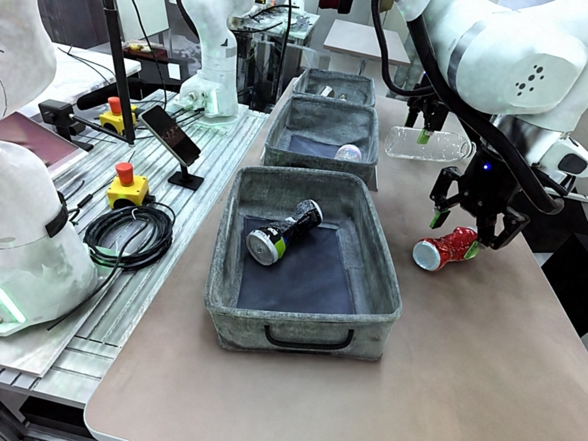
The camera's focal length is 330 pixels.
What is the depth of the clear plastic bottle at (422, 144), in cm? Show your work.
True size ≈ 23.9 cm
Opposite edges: (384, 140), (475, 150)
Size in the image = √((475 − 384)² + (150 − 140)²) = 92 px
Distance = focal length × true size ÷ size in the image = 330 × 23.9 ÷ 92 = 85.7 cm
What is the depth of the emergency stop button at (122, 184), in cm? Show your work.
True size ≈ 8.3 cm
Opposite edges: (109, 187), (147, 181)
Size in the image = √((147 − 109)² + (187 − 181)²) = 38 px
Distance = focal length × true size ÷ size in the image = 330 × 8.3 ÷ 38 = 72.1 cm
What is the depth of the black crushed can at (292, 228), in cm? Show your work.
True size ≈ 12.9 cm
Opposite edges: (251, 254), (321, 212)
Size in the image = √((321 − 251)² + (254 − 212)²) = 82 px
Distance = focal length × true size ÷ size in the image = 330 × 12.9 ÷ 82 = 51.9 cm
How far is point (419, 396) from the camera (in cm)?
39.0
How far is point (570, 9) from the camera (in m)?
0.322
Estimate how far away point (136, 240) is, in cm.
69.8
